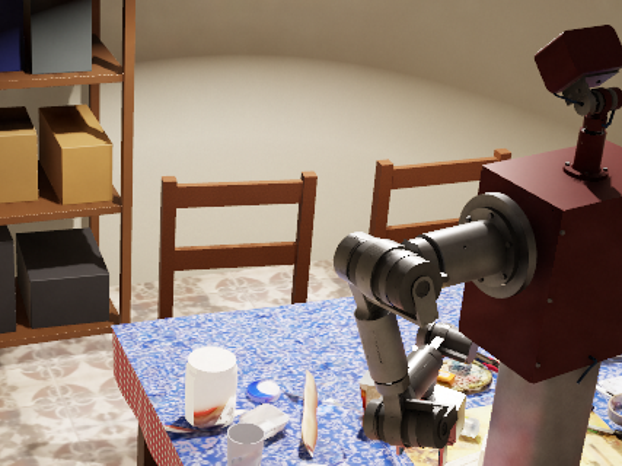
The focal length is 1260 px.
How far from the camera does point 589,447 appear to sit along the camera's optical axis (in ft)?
8.475

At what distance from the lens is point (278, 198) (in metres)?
3.250

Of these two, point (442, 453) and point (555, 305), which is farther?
point (442, 453)

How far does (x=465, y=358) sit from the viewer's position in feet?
6.834

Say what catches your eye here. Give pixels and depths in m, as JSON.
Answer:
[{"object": "blue-and-white lid", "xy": [265, 392], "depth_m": 2.653}, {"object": "grey cup", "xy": [246, 433], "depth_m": 2.424}, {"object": "white jar", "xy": [210, 411], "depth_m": 2.512}]

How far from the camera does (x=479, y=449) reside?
2.549 m

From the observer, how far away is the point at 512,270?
179.6 cm

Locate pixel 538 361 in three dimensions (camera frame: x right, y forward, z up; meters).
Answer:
(0.337, 1.866, -0.191)

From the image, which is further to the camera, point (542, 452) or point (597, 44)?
point (542, 452)

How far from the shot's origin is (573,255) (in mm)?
1808

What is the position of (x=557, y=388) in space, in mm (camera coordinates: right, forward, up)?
(385, 1969, -243)

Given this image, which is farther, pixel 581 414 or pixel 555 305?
pixel 581 414

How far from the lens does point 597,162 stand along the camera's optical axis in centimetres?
186.3

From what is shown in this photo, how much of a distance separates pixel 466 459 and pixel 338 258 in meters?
0.852

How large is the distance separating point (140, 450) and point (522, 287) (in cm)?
139.9

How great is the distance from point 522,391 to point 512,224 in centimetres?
34.7

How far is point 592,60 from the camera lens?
5.946 feet

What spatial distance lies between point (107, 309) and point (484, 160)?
4.302ft
